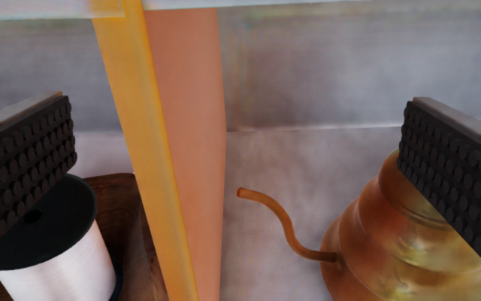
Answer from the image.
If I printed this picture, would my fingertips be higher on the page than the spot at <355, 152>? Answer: yes
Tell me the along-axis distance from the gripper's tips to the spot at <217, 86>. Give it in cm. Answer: 28.4cm
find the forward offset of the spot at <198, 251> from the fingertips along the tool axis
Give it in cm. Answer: 7.7cm
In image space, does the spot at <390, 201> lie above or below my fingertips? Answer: below
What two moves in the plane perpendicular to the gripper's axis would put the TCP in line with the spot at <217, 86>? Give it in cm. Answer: left 2.2cm, down 4.5cm
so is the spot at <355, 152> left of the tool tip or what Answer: no
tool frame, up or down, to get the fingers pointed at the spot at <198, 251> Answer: down
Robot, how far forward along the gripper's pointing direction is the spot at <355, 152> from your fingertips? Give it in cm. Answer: 34.3cm
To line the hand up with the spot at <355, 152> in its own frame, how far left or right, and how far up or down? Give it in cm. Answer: right 13.8cm, down 13.6cm
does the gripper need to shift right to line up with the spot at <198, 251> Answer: no
